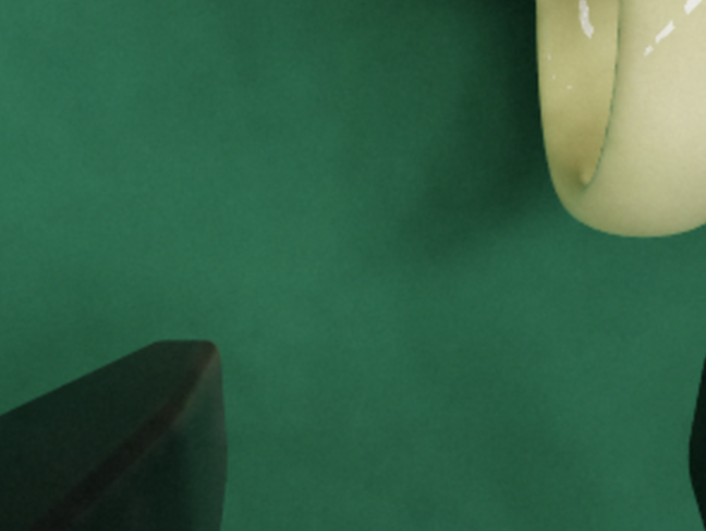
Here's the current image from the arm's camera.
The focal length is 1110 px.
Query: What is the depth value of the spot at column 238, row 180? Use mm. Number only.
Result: 178
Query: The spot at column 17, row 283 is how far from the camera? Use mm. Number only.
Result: 179
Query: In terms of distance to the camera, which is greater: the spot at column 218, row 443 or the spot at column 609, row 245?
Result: spot at column 609, row 245
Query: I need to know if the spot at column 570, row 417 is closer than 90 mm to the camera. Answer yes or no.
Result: No.
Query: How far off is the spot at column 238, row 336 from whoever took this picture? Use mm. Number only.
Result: 178
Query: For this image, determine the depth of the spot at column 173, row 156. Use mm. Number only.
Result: 177
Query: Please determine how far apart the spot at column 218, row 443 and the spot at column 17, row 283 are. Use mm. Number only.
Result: 118
